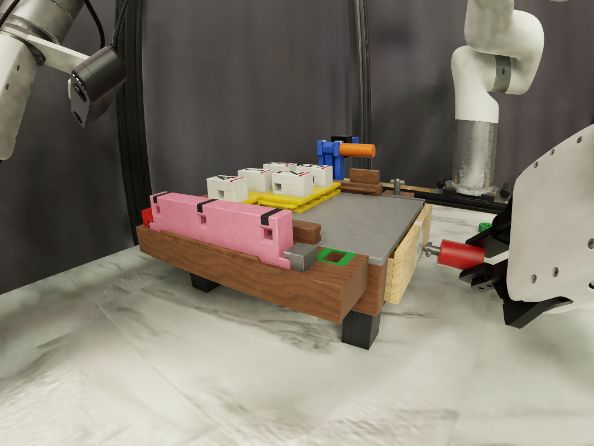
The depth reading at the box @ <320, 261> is 205 millimeters.
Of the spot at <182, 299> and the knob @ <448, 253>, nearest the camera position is the knob @ <448, 253>.
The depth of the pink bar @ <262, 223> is 196 millimeters.
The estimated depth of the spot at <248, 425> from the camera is 170 millimeters.
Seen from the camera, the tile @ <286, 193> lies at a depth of 324 millimeters.
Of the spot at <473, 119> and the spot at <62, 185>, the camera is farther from the spot at <473, 119>.
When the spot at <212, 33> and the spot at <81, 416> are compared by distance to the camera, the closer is the spot at <81, 416>.
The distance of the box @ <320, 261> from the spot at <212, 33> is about 512 millimeters.
